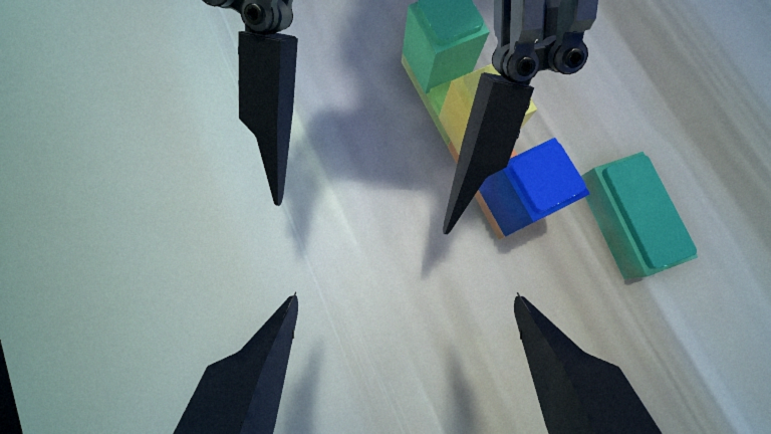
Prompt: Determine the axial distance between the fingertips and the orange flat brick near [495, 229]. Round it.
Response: 4in.

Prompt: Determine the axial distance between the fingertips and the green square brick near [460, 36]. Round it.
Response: 5in.

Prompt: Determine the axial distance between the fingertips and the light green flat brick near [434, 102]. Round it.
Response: 5in.

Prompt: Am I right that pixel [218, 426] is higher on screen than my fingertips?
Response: No.

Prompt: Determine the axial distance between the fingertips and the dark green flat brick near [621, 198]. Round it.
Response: 4in.

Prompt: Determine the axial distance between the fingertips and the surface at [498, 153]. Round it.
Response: 1in.

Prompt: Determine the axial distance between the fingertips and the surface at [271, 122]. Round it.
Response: 1in.

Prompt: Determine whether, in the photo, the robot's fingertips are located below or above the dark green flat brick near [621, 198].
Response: Below.

